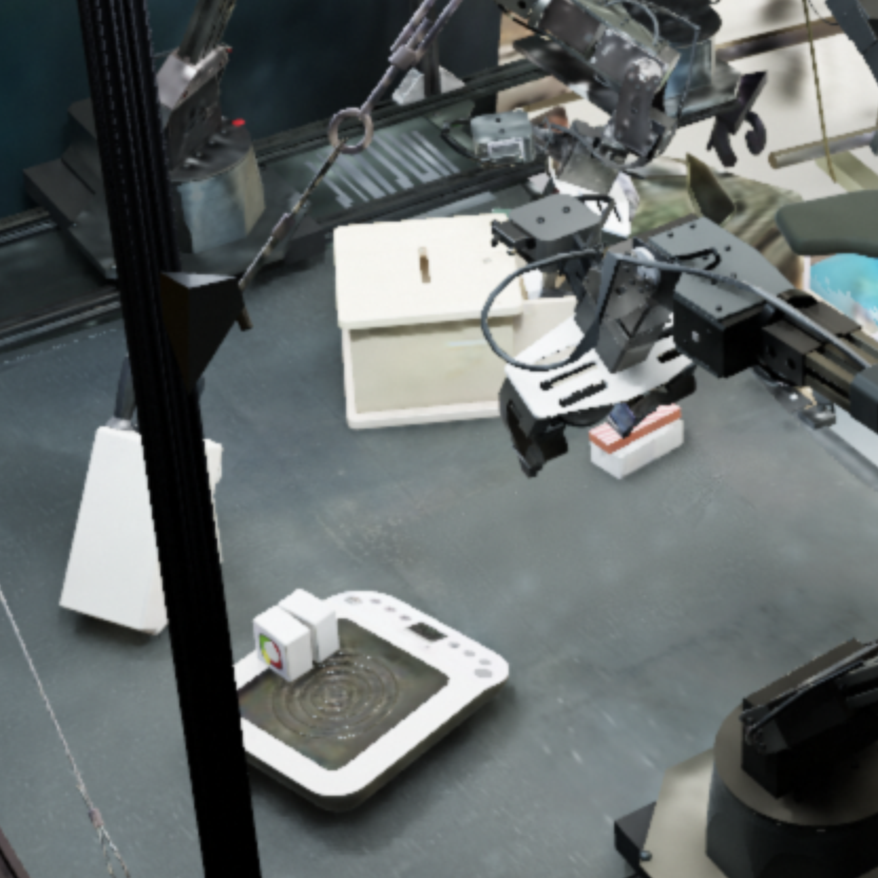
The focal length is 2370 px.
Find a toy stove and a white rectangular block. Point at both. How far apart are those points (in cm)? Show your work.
Toy stove: at (387, 661), depth ≈ 165.4 cm
White rectangular block: at (271, 634), depth ≈ 162.7 cm
Gap in the image plane ≈ 8.1 cm
Depth gap = 165.4 - 162.7 = 2.7 cm
Total distance = √(gap in the image plane² + depth gap²) = √(8.1² + 2.7²) = 8.5 cm
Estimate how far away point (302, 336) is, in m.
2.077
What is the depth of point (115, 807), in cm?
158.6
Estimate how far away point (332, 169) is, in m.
2.335
